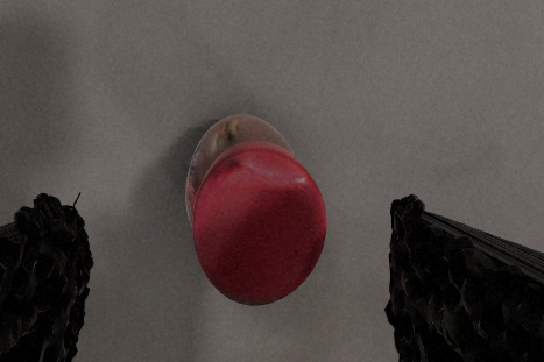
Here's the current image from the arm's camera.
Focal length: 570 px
[request] Compute the x-y correction (tool frame, no approach) needed to point the gripper at the surface at x=317, y=76. Answer in mm.
[reply] right by 22 millimeters and up by 3 millimeters
[request] how far from the surface at x=380, y=268 are the gripper tips right now
Answer in mm.
[reply] 93 millimeters
[request] The surface at x=374, y=169: how far in front of the fingers, along the direction the hand points in mm?
[reply] 71 millimeters
[request] Relative to where the hand is now, is the surface at x=374, y=169 left or right?
[reply] right
[request] How much farther forward along the gripper's axis is the surface at x=317, y=76 than the fingertips in mm?
[reply] 78 millimeters
